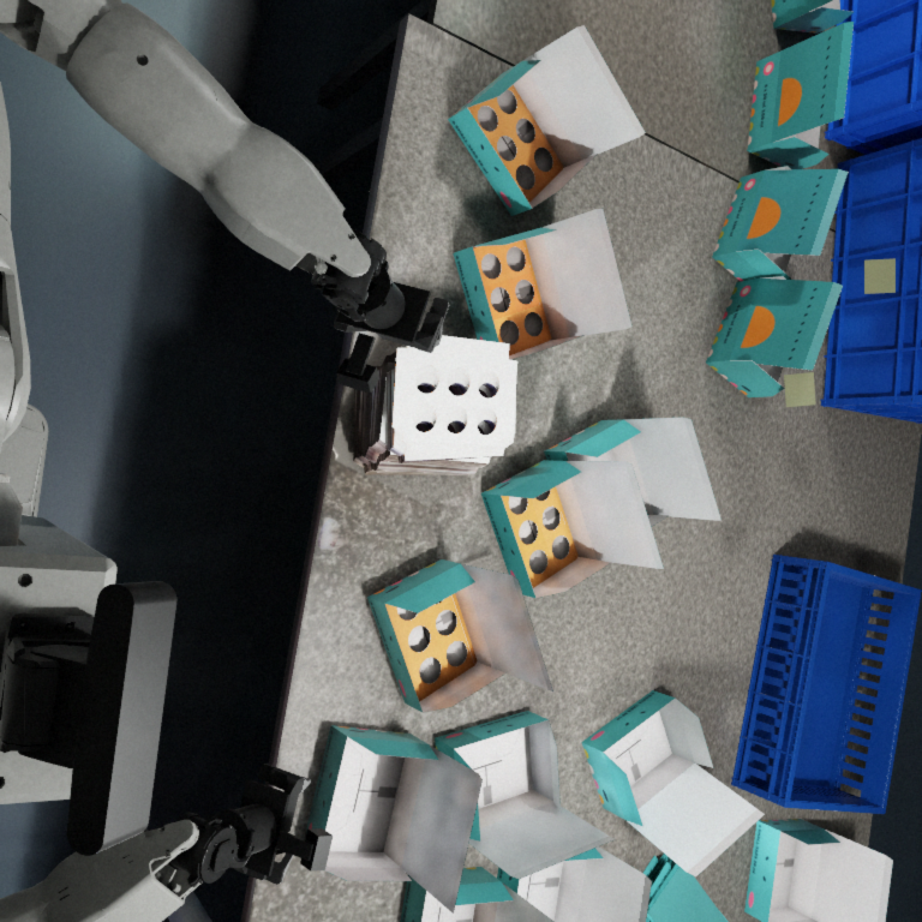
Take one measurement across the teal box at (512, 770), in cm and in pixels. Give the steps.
Physical size ~ 26.0 cm
Endpoints: (492, 720), (551, 865)
Size in pixels = sqrt((551 - 492)**2 + (865 - 720)**2) = 157 px
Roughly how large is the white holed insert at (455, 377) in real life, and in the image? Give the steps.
Physical size ~ 16.1 cm
Endpoints: (451, 442), (458, 337)
Size in pixels = sqrt((458 - 451)**2 + (442 - 337)**2) = 105 px
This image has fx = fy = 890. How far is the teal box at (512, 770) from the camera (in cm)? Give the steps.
Distance = focal length * physical size / size in pixels = 890 * 26.0 / 157 = 147.4 cm
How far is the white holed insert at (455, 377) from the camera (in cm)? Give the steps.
Distance = focal length * physical size / size in pixels = 890 * 16.1 / 105 = 136.5 cm
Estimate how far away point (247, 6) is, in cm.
193.9
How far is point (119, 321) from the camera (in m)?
1.814
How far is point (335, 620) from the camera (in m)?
1.396
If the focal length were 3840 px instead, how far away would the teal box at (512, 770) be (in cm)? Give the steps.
Distance = focal length * physical size / size in pixels = 3840 * 26.0 / 157 = 635.9 cm
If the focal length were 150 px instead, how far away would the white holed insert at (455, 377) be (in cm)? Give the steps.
Distance = focal length * physical size / size in pixels = 150 * 16.1 / 105 = 23.0 cm
